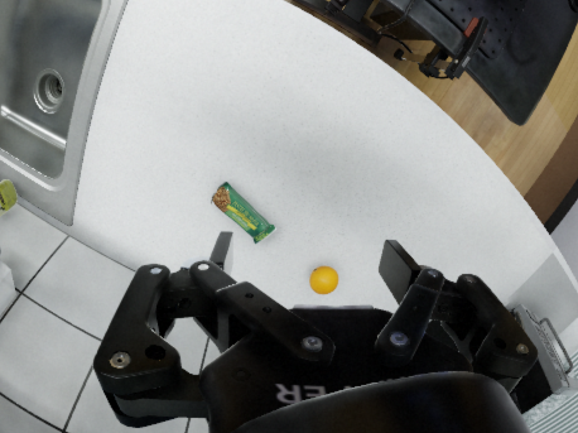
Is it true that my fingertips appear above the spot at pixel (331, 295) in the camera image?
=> yes
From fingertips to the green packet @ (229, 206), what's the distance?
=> 0.336 metres
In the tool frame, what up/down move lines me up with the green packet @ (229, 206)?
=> 0.083 metres down
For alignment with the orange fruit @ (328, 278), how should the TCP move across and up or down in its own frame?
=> 0.099 metres right; 0.225 metres down
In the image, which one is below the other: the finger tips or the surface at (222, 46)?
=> the finger tips
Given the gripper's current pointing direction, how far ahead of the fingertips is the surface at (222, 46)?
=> 0.280 metres
